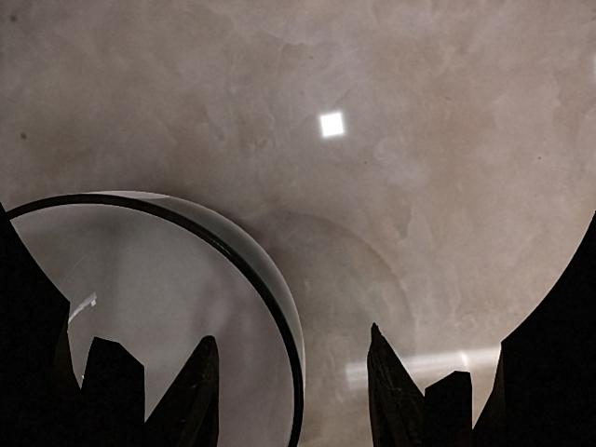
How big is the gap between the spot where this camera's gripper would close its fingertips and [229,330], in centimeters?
5.1

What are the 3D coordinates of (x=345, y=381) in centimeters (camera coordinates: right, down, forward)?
(2.2, 7.2, 16.9)

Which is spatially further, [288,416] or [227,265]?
[227,265]

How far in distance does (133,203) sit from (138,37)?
3.70 inches

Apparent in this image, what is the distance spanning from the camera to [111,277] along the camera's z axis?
155mm

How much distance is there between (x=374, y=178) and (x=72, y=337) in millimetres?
142

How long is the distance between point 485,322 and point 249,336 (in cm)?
10.2

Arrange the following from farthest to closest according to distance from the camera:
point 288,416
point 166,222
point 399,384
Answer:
point 166,222, point 288,416, point 399,384

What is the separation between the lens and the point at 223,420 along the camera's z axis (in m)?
0.152

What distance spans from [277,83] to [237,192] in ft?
0.158

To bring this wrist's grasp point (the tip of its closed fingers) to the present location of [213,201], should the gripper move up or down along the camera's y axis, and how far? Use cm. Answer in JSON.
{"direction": "up", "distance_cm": 4.8}

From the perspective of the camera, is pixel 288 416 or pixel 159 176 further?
pixel 159 176

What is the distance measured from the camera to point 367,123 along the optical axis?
153 millimetres

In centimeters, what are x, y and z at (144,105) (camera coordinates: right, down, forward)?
(-6.5, -5.0, 15.7)

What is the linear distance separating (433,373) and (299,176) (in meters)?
0.106

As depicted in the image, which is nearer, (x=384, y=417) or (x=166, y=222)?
(x=384, y=417)

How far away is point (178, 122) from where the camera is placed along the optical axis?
15.7 cm

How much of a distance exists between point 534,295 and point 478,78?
9.4 cm

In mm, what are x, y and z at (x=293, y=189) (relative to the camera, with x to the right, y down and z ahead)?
(-2, -14, 159)

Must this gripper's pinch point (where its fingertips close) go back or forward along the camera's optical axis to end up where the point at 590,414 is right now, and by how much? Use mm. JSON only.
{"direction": "back", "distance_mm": 99}

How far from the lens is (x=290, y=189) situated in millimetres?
159

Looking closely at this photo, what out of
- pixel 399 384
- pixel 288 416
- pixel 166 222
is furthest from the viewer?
pixel 166 222

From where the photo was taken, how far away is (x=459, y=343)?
16.4 centimetres

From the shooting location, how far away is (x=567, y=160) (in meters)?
0.151

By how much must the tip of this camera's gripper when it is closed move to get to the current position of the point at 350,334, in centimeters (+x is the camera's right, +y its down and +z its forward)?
(2.4, 1.1, 5.0)

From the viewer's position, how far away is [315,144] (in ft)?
0.510

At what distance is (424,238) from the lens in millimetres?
158
